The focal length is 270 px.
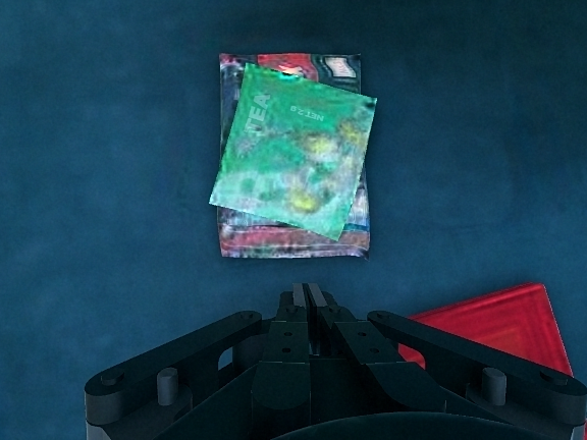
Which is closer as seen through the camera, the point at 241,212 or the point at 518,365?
the point at 518,365

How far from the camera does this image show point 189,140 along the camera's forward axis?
198mm

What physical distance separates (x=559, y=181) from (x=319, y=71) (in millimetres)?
189

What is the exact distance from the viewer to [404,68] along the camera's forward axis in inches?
8.18

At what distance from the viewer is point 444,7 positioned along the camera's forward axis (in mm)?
212

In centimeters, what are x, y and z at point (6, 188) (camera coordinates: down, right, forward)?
(-2.2, -20.9, 19.0)

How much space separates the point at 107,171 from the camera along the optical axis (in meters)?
0.194

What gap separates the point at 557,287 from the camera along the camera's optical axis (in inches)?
7.94

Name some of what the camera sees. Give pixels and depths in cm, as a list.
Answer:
- green sachet (314, 180): 17.8 cm

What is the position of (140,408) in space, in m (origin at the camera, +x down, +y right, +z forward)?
(0.048, -0.039, 0.068)

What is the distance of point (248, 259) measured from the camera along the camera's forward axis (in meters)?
0.194

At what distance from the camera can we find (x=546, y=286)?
0.201 m

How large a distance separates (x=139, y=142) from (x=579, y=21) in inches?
13.35

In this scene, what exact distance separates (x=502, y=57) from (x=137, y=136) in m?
0.277

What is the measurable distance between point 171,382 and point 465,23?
0.935ft

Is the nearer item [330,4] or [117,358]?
[117,358]

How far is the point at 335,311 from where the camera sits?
11.1 centimetres
